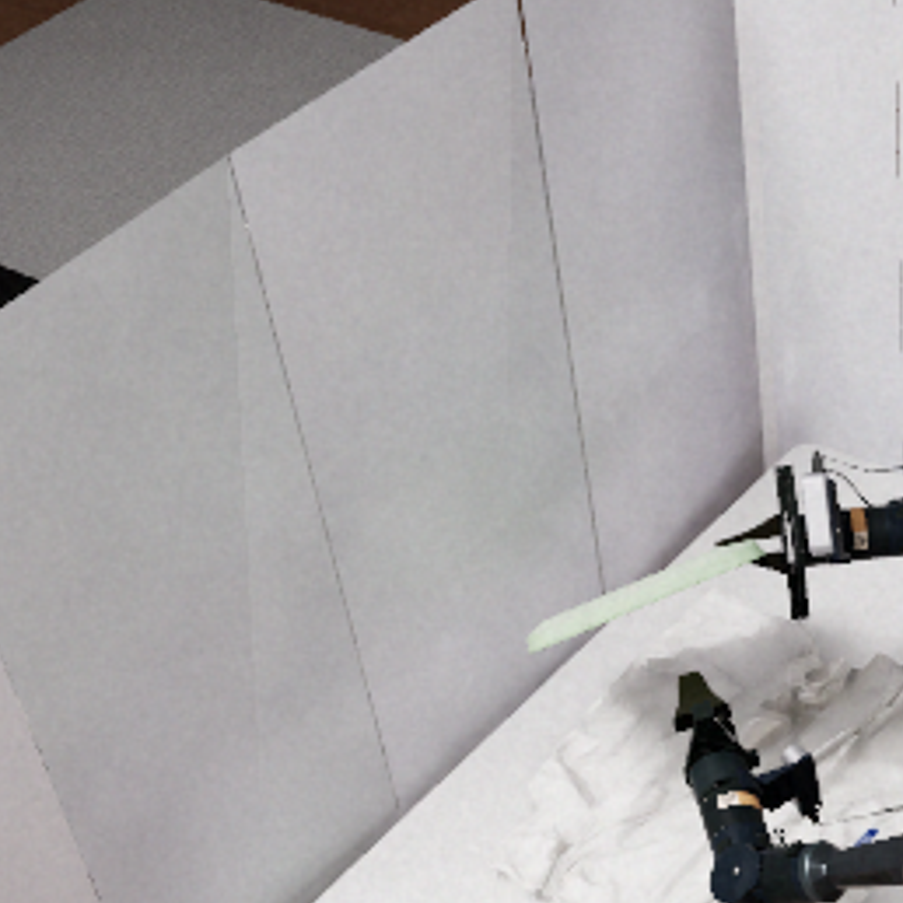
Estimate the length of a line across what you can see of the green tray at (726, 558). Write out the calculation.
Actual size: about 24.9 cm
Edges: (529, 640), (759, 544)
Apparent size = sqrt((759 - 529)^2 + (640 - 544)^2) = 249 px
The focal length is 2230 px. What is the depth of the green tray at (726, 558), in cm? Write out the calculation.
Distance = focal length * actual size / apparent size = 2230 * 24.9 / 249 = 223.0 cm
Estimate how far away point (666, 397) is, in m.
2.794
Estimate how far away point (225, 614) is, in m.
2.253
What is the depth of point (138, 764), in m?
2.223
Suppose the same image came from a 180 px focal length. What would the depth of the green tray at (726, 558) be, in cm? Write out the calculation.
Distance = focal length * actual size / apparent size = 180 * 24.9 / 249 = 18.0 cm
